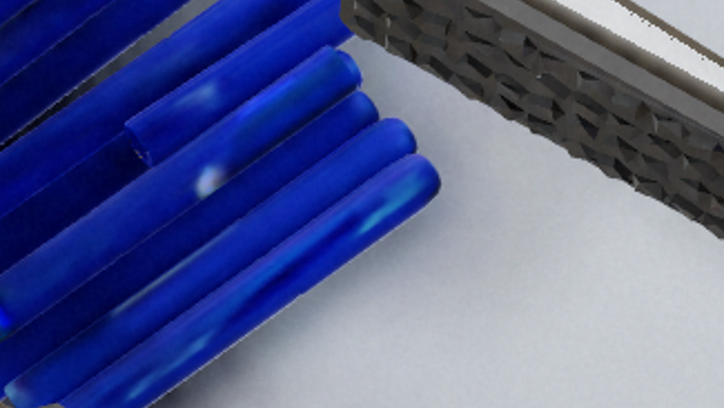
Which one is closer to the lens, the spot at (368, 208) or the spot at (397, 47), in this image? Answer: The spot at (397, 47).
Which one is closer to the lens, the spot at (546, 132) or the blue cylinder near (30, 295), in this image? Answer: The spot at (546, 132).
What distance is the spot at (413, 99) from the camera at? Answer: ~47.7 centimetres.
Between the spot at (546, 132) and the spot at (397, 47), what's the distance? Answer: ~1.7 centimetres.
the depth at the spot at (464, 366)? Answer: ~45.7 centimetres.
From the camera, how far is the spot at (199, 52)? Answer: ~47.5 centimetres.
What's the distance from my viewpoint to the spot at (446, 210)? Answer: ~46.8 centimetres.
